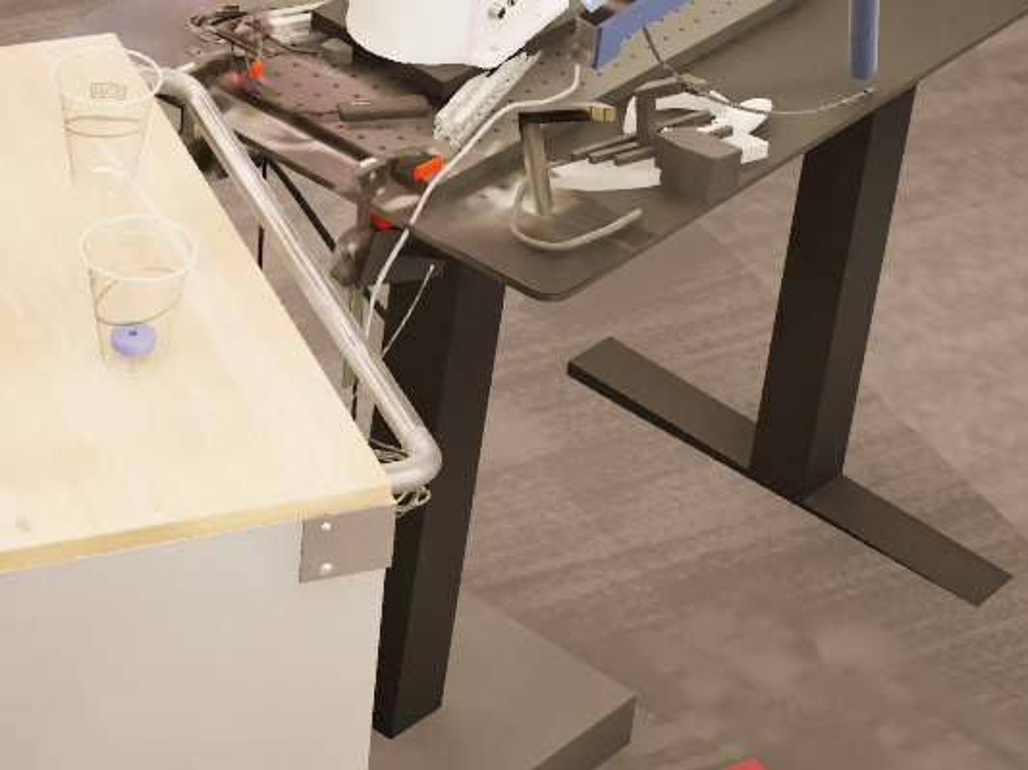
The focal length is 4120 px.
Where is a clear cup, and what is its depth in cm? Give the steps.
Pixel: (137, 309)
Edge pixels: (137, 214), (137, 376)
Size in the image = 376 − 214 = 162 px
Physical size ≈ 13.0 cm
Distance = focal length × physical size ÷ size in the image = 4120 × 13.0 ÷ 162 = 330.6 cm
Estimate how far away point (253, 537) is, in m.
3.208
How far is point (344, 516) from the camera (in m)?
3.231
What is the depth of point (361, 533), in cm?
324.9
